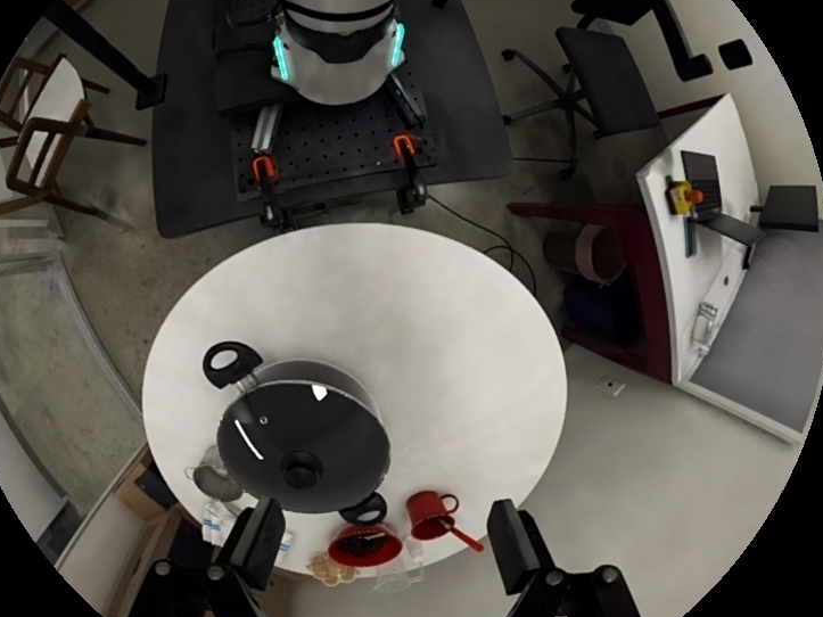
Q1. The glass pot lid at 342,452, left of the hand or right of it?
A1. Left

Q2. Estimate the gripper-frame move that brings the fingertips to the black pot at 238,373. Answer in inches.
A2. Left 7.4 in; down 2.2 in; forward 8.6 in

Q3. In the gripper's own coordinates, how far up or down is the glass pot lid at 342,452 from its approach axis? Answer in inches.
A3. Down 6.4 in

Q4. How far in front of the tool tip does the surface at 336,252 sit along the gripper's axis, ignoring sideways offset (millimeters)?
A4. 350 mm

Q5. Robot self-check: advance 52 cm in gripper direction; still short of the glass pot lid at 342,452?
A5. No

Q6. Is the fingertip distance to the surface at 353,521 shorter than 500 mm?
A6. Yes

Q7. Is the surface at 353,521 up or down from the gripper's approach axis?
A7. Down

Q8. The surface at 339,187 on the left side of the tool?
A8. Yes

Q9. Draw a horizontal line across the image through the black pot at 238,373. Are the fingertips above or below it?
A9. Below

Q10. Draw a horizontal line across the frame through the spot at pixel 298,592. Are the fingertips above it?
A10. Yes

